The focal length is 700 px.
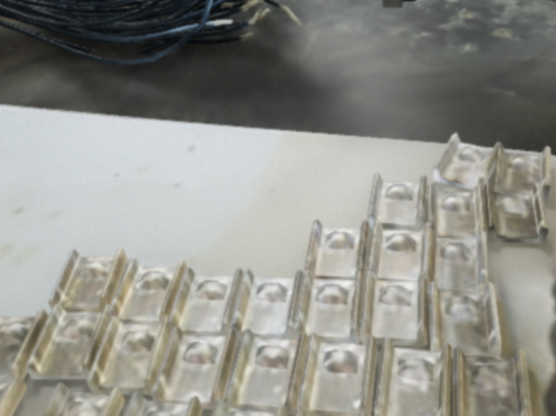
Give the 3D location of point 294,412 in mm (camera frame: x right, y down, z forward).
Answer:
(3, 36, 125)

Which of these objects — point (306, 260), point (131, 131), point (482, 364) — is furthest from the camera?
point (131, 131)

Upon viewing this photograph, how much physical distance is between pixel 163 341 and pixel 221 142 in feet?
0.235

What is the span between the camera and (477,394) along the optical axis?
4.93 inches

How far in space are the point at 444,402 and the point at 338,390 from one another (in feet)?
0.063

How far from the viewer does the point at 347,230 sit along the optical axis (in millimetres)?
161

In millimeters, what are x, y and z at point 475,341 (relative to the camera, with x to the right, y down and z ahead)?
(38, 25, 134)

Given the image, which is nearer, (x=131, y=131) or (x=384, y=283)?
(x=384, y=283)

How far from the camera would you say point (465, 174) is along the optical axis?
17.1 centimetres

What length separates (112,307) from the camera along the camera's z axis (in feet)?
0.490

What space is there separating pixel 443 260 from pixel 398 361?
0.092 ft

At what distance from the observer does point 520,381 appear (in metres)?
0.123

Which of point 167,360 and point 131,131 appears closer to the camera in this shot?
point 167,360

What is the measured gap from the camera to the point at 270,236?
166 mm

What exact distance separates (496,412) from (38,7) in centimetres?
26.3

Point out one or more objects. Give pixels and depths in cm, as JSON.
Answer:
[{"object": "corner connector", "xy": [513, 174], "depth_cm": 16.8}, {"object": "row connector", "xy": [422, 391], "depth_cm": 12.7}]

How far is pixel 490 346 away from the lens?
0.431 feet

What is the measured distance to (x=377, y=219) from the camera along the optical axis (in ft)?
0.533
